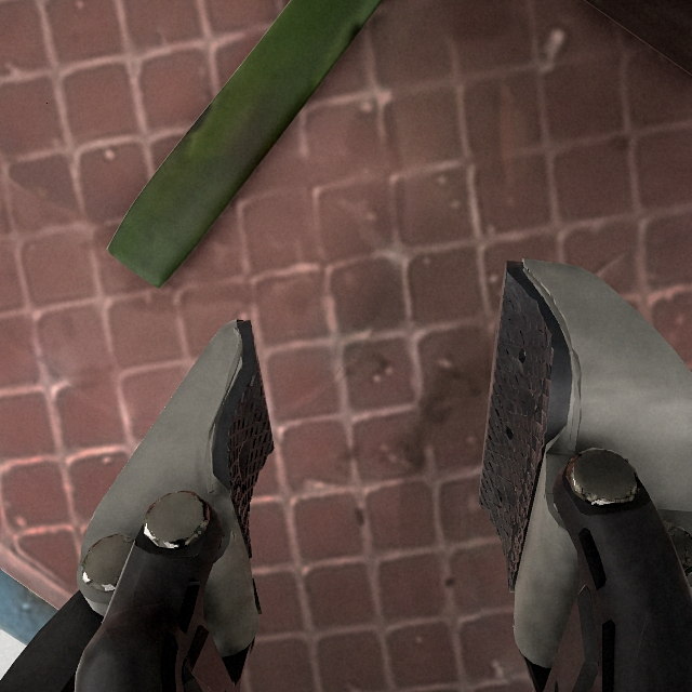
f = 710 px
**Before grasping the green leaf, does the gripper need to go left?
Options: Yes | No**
Yes

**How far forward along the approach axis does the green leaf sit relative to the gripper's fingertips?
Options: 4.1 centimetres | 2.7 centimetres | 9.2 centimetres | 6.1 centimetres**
9.2 centimetres

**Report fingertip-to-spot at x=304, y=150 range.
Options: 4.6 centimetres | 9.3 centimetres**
9.3 centimetres

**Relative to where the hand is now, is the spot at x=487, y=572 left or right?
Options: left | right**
right

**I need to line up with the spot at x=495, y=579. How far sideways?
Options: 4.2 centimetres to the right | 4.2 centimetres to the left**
4.2 centimetres to the right

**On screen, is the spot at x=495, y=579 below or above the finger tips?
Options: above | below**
below

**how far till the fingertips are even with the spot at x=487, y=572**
0.8 centimetres.

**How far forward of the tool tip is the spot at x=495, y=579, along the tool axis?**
0.6 centimetres.

